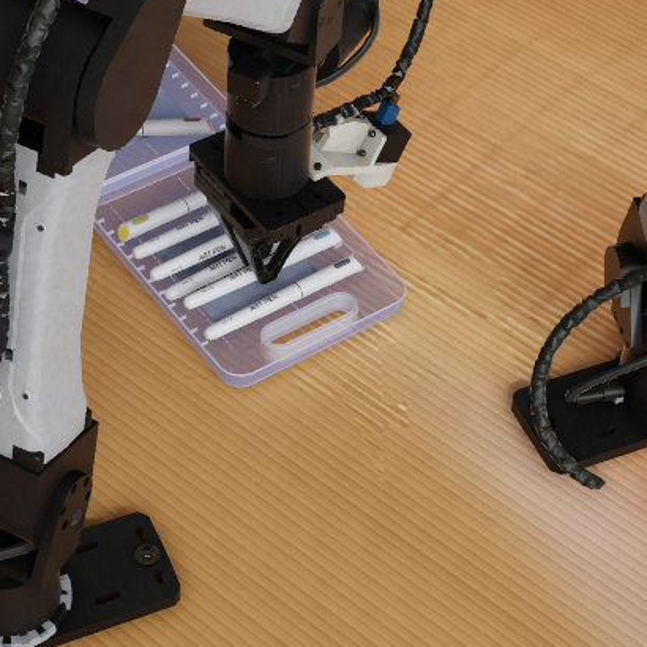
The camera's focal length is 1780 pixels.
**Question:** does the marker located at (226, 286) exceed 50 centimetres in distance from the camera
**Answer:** Yep.

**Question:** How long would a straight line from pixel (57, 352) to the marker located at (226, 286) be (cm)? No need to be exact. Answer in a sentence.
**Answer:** The vector from pixel (57, 352) to the marker located at (226, 286) has a length of 31 centimetres.

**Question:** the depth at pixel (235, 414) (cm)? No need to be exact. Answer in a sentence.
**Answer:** The camera is separated from pixel (235, 414) by 120 centimetres.

